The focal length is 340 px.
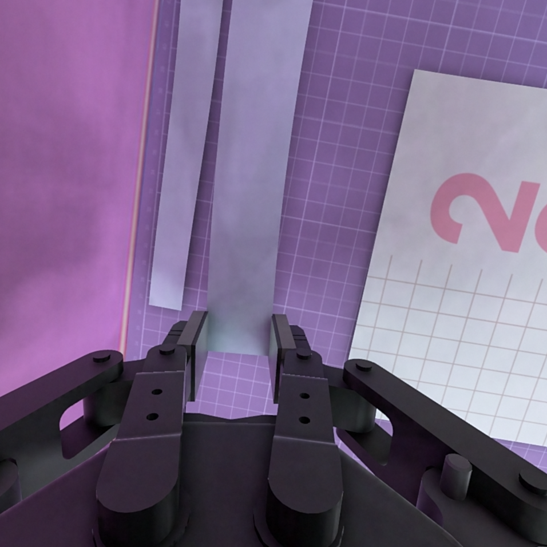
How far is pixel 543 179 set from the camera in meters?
0.173

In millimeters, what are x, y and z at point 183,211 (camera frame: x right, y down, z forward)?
(-48, -33, 182)

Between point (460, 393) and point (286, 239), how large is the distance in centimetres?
13.4

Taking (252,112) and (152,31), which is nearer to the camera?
(252,112)

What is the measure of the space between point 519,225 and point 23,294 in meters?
0.222

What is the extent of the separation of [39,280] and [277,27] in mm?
128

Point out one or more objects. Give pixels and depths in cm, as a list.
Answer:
- white paper strip (244,141): 13.9 cm

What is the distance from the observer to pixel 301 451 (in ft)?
0.203

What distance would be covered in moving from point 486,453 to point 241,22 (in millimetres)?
155

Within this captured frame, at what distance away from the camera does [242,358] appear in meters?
0.205

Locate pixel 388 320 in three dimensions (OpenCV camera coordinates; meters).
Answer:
(0.064, 0.026, 0.193)

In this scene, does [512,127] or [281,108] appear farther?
[512,127]

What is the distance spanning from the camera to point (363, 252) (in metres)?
0.187

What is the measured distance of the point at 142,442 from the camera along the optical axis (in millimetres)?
61

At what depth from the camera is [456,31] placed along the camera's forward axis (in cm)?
16.1

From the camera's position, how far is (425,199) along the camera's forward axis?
177 mm

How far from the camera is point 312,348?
202 millimetres

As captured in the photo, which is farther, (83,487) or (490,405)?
(490,405)
